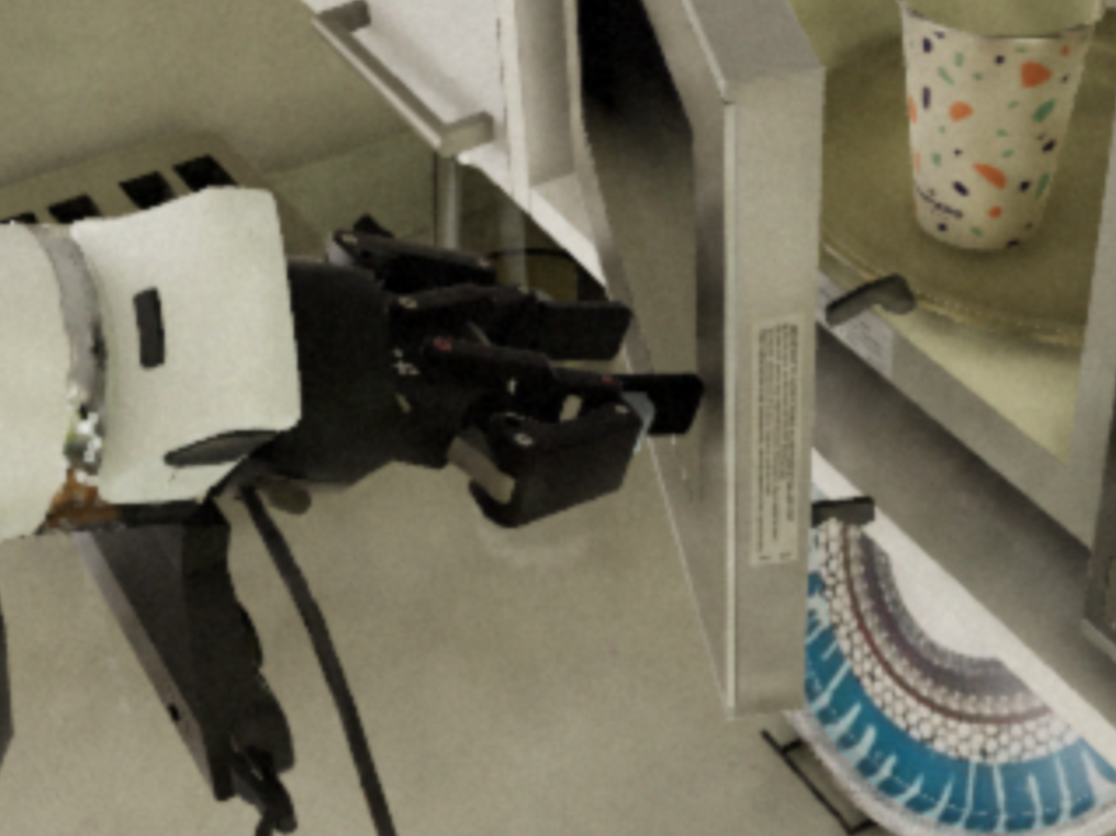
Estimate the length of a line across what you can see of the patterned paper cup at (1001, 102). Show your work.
True span ≈ 7.1 cm
Endpoints: (906, 73), (1066, 123)
Span in pixels = √((1066 - 906)² + (123 - 73)²) = 168 px
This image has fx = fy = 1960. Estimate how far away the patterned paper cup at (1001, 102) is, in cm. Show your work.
Depth = focal length × true span / span in pixels = 1960 × 7.1 / 168 = 82.8 cm
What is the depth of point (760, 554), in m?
0.67
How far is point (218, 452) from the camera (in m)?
0.52
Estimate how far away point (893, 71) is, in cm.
100.4
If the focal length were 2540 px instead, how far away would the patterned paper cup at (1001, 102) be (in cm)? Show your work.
Depth = focal length × true span / span in pixels = 2540 × 7.1 / 168 = 107.3 cm
